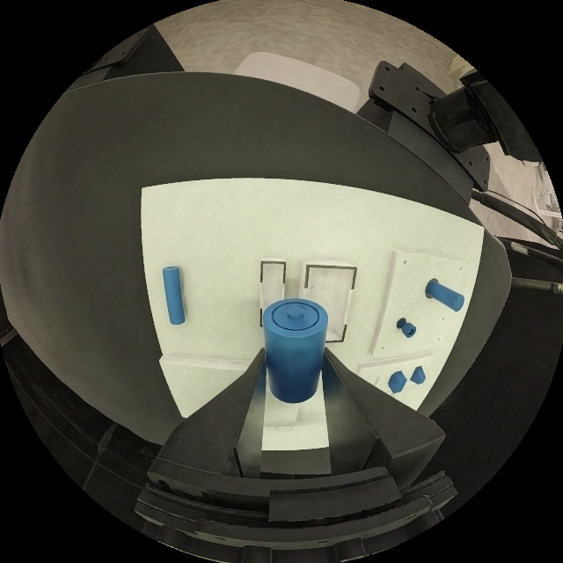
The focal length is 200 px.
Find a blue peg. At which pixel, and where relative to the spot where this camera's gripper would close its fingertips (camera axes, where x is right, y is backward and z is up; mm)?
[439,291], offset (139, -36, 34)

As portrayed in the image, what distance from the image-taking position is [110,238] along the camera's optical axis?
5.77 inches

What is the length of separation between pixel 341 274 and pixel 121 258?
0.21 m

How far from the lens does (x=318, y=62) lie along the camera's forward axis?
58.3cm

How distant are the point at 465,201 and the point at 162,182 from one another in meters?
0.33

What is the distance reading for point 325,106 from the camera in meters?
0.12

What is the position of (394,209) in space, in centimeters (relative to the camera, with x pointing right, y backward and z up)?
(9.9, -14.6, 6.3)

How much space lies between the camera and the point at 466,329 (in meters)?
0.21

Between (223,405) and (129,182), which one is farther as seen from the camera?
(129,182)

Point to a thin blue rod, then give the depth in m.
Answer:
(171, 299), 0.146 m

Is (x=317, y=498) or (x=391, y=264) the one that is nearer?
(x=317, y=498)

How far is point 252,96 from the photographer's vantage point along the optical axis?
118mm

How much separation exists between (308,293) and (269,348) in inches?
2.92

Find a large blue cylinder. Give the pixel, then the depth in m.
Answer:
(286, 337), 0.083 m

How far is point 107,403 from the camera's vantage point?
8.95 inches

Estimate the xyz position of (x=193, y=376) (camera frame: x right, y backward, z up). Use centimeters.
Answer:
(-9.0, -17.4, -9.8)

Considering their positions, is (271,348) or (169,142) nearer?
(271,348)

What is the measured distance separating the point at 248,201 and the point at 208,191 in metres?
0.03

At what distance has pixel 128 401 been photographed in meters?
0.22

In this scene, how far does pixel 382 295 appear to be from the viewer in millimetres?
170
